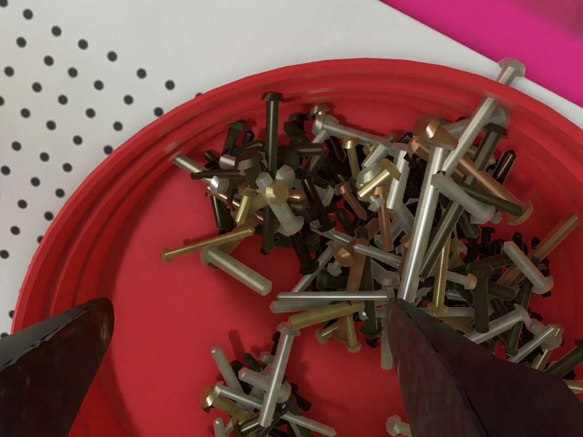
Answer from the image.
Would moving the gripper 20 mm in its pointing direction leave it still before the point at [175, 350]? Yep.
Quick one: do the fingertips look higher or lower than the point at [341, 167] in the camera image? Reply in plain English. In the camera image, the fingertips appear lower than the point at [341, 167].
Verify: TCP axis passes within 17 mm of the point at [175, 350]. Nope.
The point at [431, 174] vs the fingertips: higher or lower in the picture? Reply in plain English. The point at [431, 174] is higher in the picture.
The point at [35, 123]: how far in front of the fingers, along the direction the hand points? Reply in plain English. In the gripper's forward direction, the gap from the tips to the point at [35, 123] measures 34 mm.
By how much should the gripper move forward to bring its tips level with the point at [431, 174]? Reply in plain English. In the pointing direction, the distance still to close between the jaws and the point at [431, 174] is 9 mm.
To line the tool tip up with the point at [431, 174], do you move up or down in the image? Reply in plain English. As shown by the wrist cam, the gripper reaches the point at [431, 174] in aim by moving up.
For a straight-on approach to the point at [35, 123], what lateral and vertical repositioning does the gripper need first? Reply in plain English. Lining up the fingers on the point at [35, 123] means moving them 50 mm left and 29 mm up.
